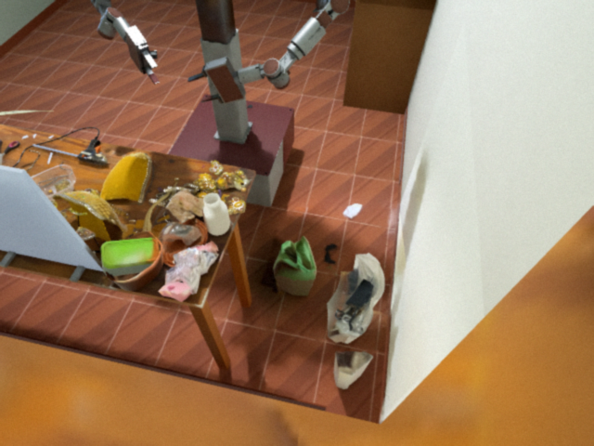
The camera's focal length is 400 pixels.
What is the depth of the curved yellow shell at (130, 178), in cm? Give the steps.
Real span ≈ 13.8 cm
Opposite edges: (110, 172), (147, 183)
Apparent span = √((147 − 110)² + (183 − 172)²) = 39 px
Distance from the camera = focal length × real span / apparent span = 400 × 13.8 / 39 = 141.5 cm
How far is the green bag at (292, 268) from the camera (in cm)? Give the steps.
Real span ≈ 20.6 cm
Opposite edges: (273, 274), (314, 263)
Apparent span = √((314 − 273)² + (274 − 263)²) = 42 px
Distance from the camera = focal length × real span / apparent span = 400 × 20.6 / 42 = 196.2 cm
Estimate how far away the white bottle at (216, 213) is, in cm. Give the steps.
Real span ≈ 7.4 cm
Opposite edges: (203, 216), (228, 211)
Apparent span = √((228 − 203)² + (216 − 211)²) = 25 px
Distance from the camera = focal length × real span / apparent span = 400 × 7.4 / 25 = 118.4 cm
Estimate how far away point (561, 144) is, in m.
0.599
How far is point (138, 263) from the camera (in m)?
1.101
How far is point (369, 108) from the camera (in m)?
2.902
